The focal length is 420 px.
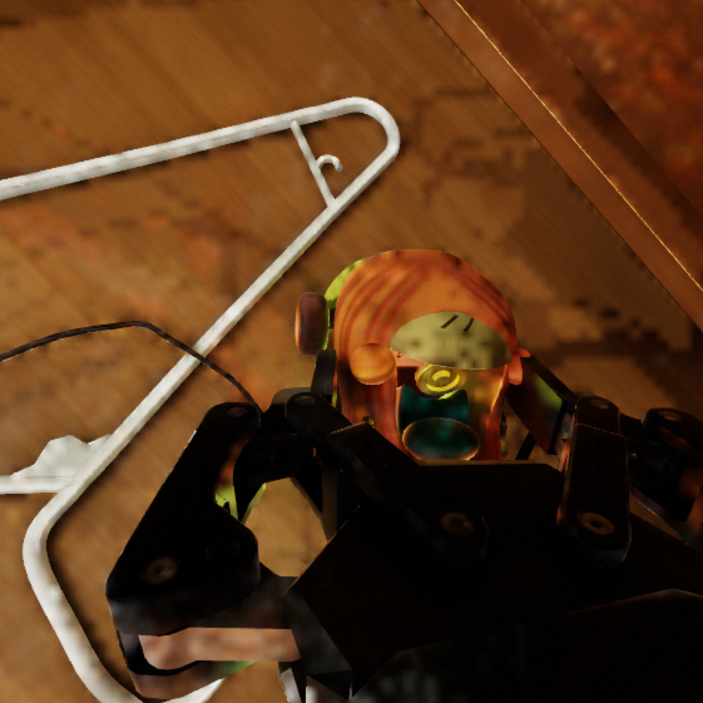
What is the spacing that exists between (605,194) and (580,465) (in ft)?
0.78

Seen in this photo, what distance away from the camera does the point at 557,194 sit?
26.4cm

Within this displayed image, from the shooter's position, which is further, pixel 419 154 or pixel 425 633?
pixel 419 154

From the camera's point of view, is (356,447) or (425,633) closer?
(425,633)

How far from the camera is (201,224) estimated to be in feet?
0.68

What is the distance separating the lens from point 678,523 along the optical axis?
0.11 meters

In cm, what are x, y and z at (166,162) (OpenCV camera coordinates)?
(-9.0, -9.2, 20.9)

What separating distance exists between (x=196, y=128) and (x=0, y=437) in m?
0.17

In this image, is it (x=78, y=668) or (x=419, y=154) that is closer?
(x=78, y=668)

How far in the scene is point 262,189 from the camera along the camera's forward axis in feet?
0.71

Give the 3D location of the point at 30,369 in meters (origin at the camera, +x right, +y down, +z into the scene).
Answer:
(-0.134, 0.008, 0.179)

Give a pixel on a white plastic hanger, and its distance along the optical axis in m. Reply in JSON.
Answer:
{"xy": [59, 458], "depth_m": 0.170}

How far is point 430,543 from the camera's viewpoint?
0.231ft

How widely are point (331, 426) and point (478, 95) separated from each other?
25.5cm

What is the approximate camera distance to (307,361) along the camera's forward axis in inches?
8.12

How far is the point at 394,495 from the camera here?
79mm

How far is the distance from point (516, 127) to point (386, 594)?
0.29 m

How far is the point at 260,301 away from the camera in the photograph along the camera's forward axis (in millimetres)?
206
